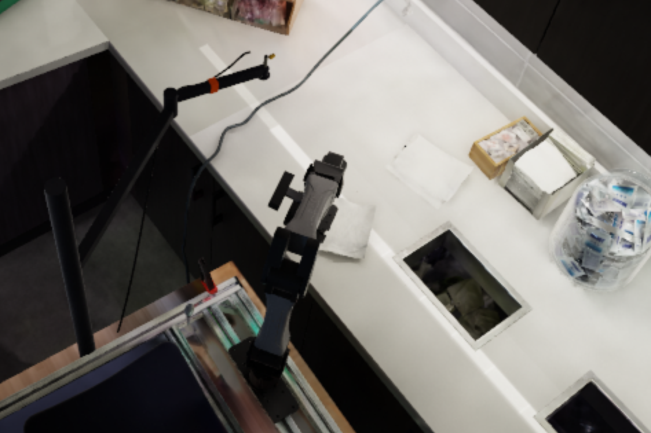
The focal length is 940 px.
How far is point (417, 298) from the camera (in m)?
2.192
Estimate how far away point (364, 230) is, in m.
2.263
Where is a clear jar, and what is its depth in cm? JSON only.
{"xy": [598, 242], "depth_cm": 209.8}
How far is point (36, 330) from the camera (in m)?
2.989
